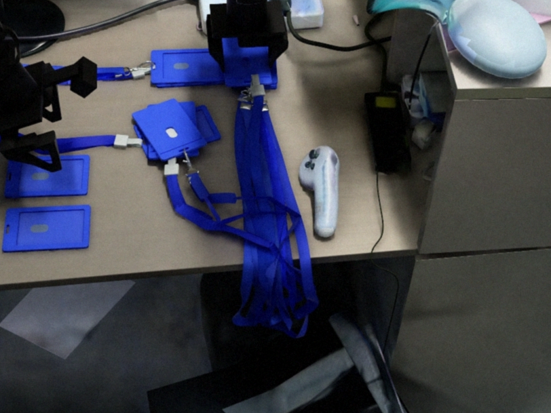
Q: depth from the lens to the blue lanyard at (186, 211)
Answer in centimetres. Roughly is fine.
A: 138 cm.
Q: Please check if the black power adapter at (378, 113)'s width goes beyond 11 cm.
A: No.
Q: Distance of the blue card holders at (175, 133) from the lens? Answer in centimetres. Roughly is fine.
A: 145 cm.
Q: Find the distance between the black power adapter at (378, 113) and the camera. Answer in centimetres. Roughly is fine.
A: 147 cm.
